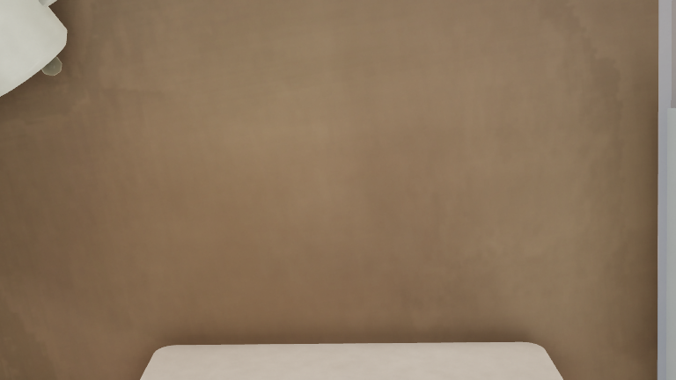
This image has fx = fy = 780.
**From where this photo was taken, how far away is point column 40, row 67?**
4.9 inches

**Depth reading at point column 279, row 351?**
5.7 inches

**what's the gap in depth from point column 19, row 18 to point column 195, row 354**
0.9 inches

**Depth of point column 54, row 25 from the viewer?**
4.9 inches

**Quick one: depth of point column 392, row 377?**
5.3 inches

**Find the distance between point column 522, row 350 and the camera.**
5.7 inches

